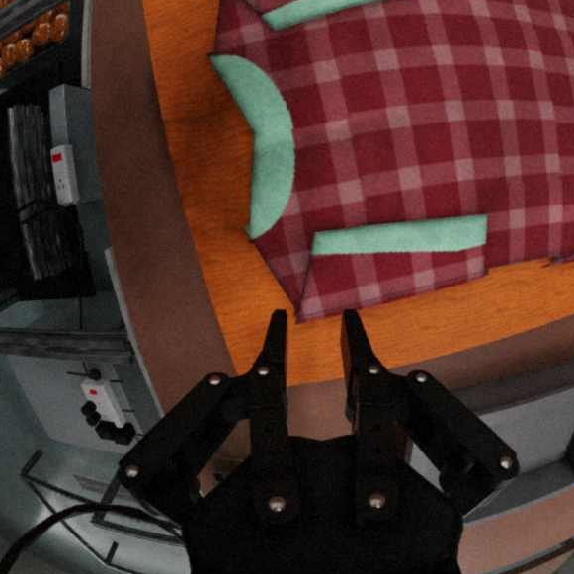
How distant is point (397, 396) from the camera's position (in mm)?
121

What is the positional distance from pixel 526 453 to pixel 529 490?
0.077 meters

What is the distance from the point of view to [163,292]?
348mm

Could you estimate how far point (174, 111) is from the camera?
193 mm

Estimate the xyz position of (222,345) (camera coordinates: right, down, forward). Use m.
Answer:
(-0.072, 0.065, 0.366)

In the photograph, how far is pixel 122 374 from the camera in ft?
2.661

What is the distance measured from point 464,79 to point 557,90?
0.279 feet

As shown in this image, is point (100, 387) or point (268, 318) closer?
point (268, 318)

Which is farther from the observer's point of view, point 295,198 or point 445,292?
point 445,292

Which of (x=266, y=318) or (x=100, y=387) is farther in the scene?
(x=100, y=387)

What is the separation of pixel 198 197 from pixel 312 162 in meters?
0.080

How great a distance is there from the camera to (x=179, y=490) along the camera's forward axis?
9.2cm

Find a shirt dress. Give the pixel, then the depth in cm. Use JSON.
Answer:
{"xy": [569, 112], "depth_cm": 16.2}

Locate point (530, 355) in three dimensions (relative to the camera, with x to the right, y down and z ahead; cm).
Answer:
(31.4, 9.6, 34.9)

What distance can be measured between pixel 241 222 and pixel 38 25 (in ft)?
3.403

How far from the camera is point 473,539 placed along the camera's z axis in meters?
0.540

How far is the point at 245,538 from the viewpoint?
74 millimetres

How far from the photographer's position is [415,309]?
0.762ft
